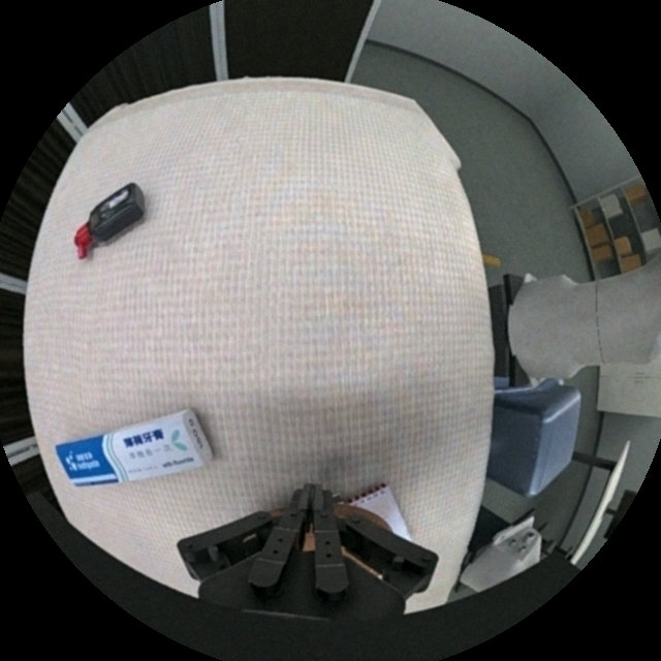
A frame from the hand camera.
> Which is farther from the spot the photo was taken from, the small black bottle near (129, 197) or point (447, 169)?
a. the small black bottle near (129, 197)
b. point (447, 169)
b
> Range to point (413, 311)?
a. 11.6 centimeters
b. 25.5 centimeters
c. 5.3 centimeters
b
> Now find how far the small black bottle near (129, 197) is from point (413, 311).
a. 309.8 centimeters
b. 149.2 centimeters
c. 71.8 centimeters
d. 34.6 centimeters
d
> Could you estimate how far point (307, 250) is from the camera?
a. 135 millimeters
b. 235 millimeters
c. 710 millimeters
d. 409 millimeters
b
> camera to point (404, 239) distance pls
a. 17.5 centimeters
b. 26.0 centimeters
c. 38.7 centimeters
b
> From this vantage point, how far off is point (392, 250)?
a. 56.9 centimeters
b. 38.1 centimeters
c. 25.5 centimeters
c
